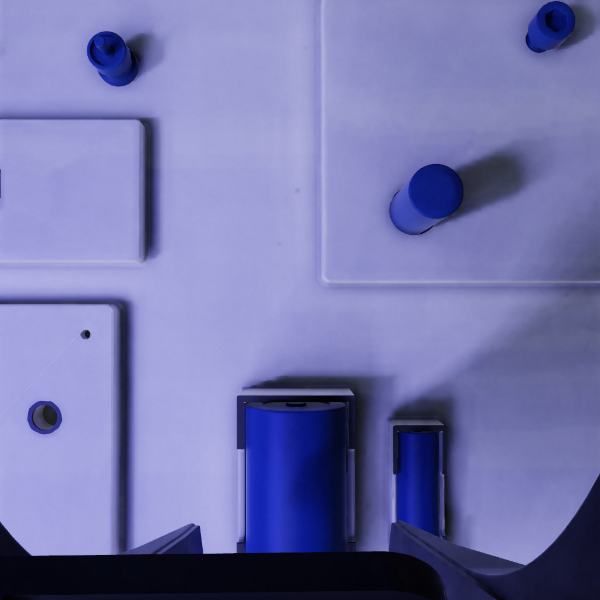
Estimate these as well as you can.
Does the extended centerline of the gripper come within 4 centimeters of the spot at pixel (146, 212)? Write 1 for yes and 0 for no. 0
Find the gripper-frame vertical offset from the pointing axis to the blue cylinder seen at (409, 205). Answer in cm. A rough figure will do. 6 centimeters up.
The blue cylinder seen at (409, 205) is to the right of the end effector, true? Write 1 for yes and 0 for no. 1
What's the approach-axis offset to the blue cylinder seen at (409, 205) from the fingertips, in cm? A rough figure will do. 6 centimeters.
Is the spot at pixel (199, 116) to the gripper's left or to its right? Left.
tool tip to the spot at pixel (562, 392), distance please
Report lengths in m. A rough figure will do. 0.12 meters.
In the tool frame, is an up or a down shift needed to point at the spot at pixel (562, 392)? Down.
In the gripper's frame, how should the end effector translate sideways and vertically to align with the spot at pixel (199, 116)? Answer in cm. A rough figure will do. 3 centimeters left / 8 centimeters up.
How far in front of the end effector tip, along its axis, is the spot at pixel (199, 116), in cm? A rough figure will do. 12 centimeters.
